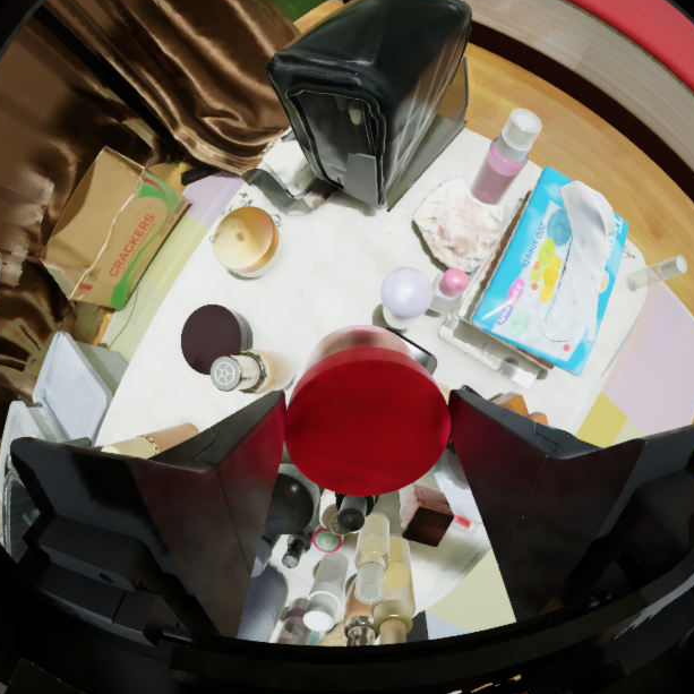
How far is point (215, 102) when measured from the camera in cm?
54.8

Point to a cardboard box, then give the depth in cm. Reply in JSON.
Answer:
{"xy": [110, 234], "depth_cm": 62.5}

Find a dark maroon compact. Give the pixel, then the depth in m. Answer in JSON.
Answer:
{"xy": [208, 335], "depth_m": 0.324}

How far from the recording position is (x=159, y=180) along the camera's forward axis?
0.651m

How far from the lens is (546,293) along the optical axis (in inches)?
9.65

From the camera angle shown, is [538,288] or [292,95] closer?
[292,95]

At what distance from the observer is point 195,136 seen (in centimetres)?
63.1

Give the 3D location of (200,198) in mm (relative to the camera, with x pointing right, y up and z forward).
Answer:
(-402, 410, 812)

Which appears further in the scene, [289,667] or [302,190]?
[302,190]

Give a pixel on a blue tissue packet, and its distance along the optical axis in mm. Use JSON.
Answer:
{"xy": [584, 233], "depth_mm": 218}

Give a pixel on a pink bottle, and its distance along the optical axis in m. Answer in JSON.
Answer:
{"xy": [493, 170], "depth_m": 0.245}

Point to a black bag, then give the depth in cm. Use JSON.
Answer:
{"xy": [382, 79], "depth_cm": 17.3}

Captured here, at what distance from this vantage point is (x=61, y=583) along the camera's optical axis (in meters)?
0.029

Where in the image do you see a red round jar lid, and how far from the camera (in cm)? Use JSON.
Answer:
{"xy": [386, 422], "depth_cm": 10.3}

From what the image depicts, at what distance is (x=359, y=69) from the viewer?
163mm

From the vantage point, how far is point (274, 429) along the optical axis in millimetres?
89

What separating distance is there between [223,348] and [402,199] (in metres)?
0.246

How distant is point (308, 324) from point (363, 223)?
12.4 cm

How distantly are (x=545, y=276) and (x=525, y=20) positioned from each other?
100.0cm

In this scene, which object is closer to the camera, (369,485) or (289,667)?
(289,667)

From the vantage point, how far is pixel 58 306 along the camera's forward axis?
2.640ft

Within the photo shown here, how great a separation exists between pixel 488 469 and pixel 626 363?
0.906 m

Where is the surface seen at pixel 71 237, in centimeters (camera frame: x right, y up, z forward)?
(-79.0, 32.0, 71.1)
